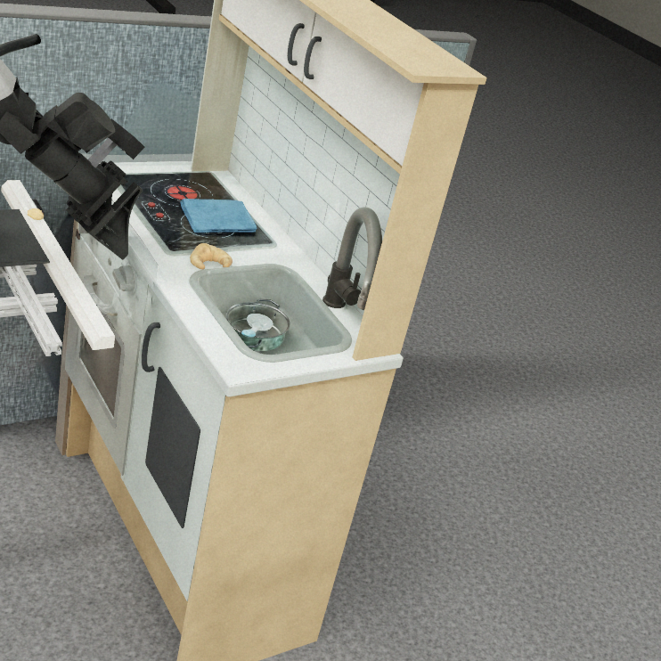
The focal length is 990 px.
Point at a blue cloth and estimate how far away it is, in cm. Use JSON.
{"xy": [205, 217], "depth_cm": 165.6}
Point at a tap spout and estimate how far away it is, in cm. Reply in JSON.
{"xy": [356, 217], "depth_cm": 143.5}
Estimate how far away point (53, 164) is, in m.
1.398
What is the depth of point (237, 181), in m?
1.831
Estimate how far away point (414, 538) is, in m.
2.083
